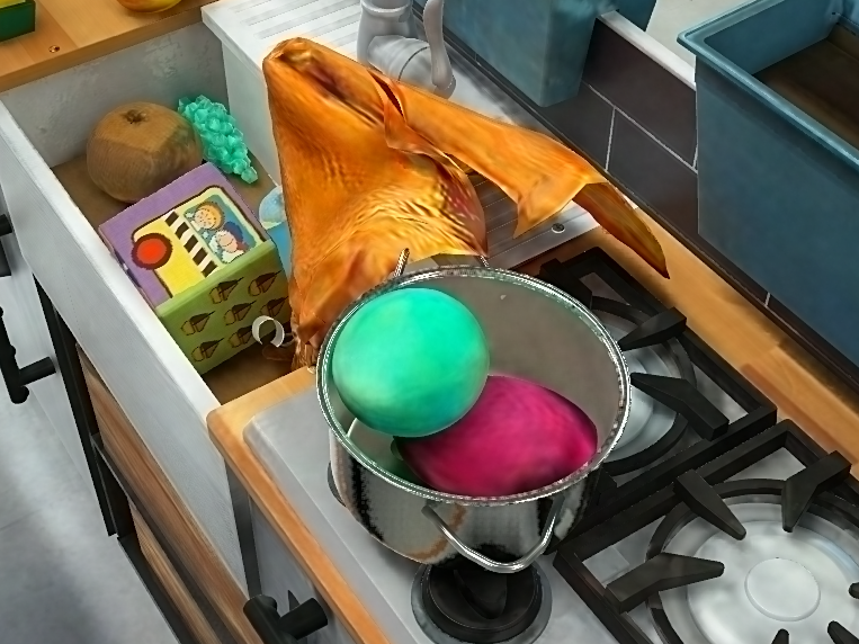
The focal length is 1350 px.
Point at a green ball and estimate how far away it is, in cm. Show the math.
Location: (409, 348)
Opposite edges: (356, 417), (465, 308)
Apparent span = √((465 − 356)² + (417 − 308)²) = 154 px
Physical span ≈ 6.3 cm
Depth = focal length × physical span ÷ apparent span = 1350 × 6.3 ÷ 154 = 55.2 cm
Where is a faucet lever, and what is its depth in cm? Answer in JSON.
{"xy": [424, 63], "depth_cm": 76.7}
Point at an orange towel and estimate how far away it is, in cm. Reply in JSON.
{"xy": [333, 136], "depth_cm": 65.4}
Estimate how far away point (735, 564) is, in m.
0.58
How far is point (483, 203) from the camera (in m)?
0.78
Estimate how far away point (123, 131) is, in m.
0.89
